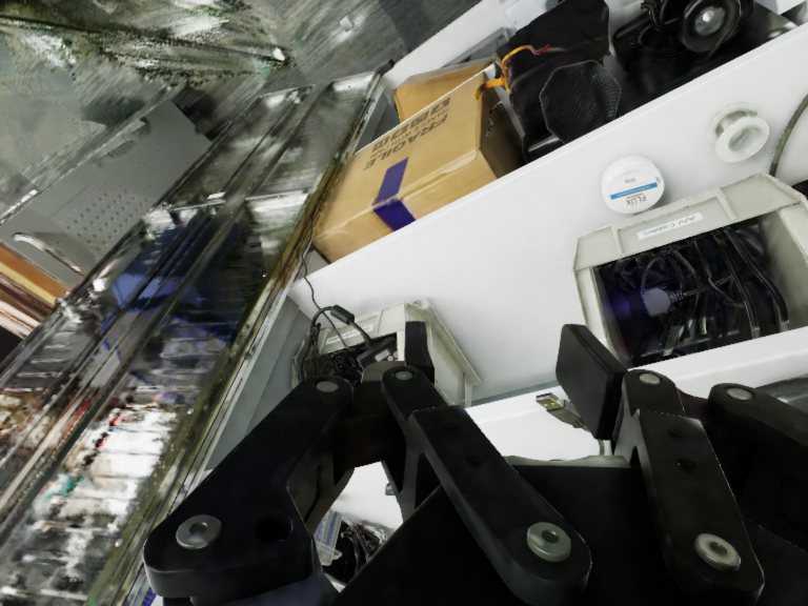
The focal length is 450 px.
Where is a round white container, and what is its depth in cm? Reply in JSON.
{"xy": [635, 173], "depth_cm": 47.6}
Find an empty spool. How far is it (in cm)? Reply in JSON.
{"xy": [752, 133], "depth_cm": 43.3}
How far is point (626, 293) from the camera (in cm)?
55.2
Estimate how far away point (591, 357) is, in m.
0.134
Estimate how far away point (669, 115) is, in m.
0.459
